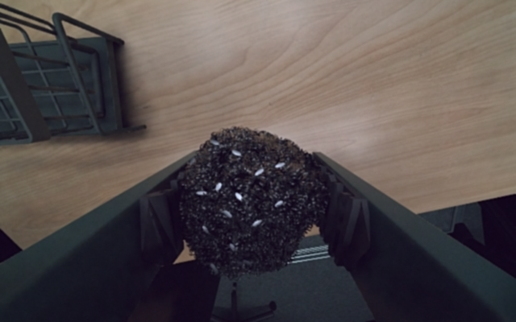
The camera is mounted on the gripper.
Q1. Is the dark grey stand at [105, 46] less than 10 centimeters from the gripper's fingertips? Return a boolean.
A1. False

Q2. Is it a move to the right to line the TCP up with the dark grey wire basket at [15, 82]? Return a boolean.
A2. False

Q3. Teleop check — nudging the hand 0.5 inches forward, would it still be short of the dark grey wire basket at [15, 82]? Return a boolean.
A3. True

